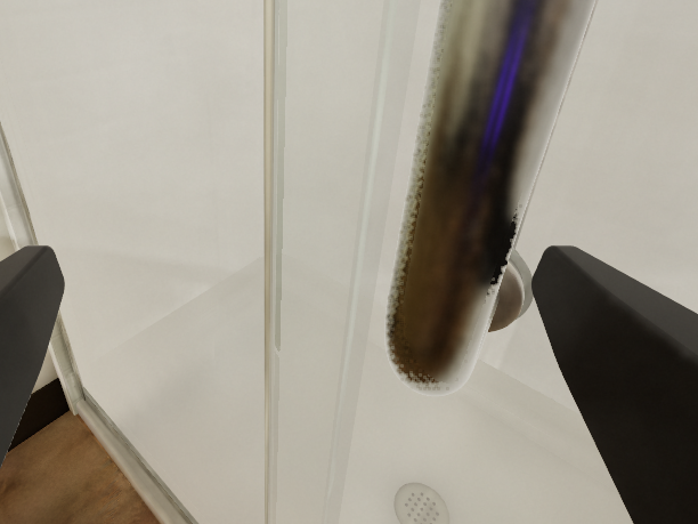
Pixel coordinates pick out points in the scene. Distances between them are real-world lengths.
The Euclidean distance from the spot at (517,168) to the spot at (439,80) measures 1.6 cm.
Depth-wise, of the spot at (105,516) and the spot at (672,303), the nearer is the spot at (672,303).
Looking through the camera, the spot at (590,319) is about 7.7 cm away.
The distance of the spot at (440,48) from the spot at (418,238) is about 3.0 cm.
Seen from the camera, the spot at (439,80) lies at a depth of 6.4 cm.
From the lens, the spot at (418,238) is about 7.8 cm away.
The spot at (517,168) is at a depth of 6.7 cm.
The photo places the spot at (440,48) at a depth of 6.2 cm.
